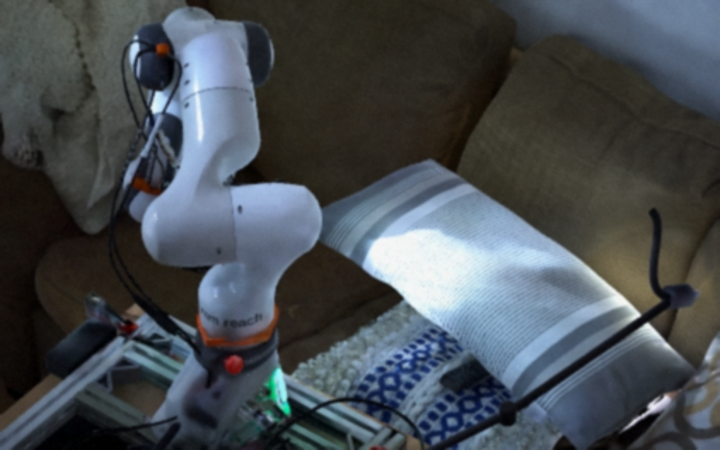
Operator: Where along the depth axis is the spot at pixel (218, 308), counting from the camera?
Robot: ~2.94 m.
Operator: Report the depth value at the striped pillow @ (463, 260).
Robot: ~3.37 m.
Operator: i need the depth for the spot at pixel (305, 101)
Robot: ~3.89 m.
Operator: Depth to the spot at pixel (350, 234), please.
Robot: ~3.43 m.
Operator: please estimate depth for the spot at pixel (153, 440)
Robot: ~3.06 m.
